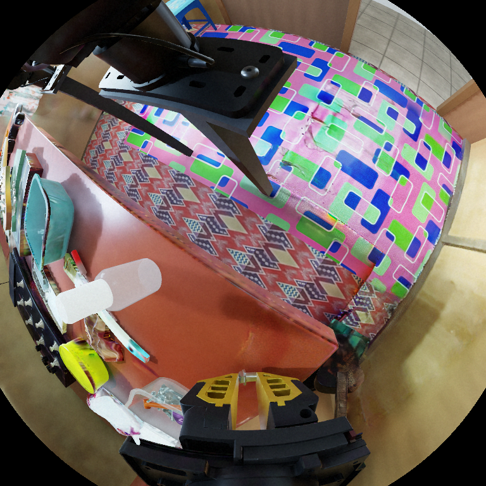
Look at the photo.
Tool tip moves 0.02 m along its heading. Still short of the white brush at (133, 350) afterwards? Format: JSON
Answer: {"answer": true}
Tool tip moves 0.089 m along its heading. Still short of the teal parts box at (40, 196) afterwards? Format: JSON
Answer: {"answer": false}
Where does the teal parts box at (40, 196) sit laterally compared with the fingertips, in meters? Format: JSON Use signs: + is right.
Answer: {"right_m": -0.306}
